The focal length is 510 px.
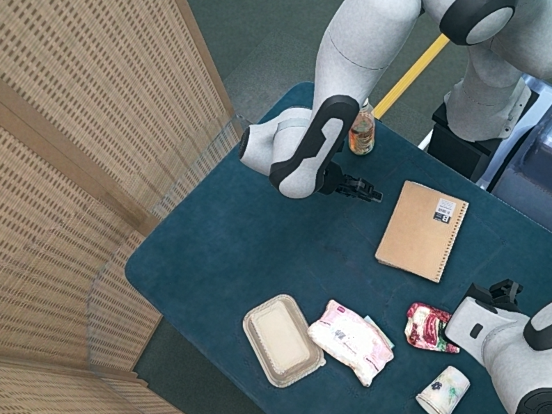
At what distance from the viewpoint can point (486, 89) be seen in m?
1.06

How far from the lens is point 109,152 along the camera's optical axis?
49.85 inches

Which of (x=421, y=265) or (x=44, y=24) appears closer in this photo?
(x=44, y=24)

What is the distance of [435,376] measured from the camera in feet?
3.54

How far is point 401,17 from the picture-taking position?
0.67 metres

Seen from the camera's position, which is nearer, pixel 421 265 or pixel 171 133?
pixel 421 265

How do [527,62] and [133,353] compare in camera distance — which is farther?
[133,353]

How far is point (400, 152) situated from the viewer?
4.178ft

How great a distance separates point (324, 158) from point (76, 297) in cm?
87.5

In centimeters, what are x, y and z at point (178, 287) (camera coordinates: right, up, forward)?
(-23.5, -19.3, 123.8)

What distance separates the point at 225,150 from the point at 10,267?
894mm

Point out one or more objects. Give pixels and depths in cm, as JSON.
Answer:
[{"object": "beige food container", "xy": [272, 325], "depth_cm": 112.0}, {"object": "white paper cup", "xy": [450, 380], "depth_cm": 101.8}, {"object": "brown spiral notebook", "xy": [426, 213], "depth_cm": 119.1}]

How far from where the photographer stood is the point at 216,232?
1.27m

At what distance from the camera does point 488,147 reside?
1.22 metres

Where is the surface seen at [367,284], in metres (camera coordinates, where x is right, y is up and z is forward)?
(0.210, -0.178, 1.169)

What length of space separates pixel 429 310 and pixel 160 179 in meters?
0.86

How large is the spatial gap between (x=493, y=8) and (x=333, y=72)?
232 millimetres

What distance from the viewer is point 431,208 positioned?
1.20m
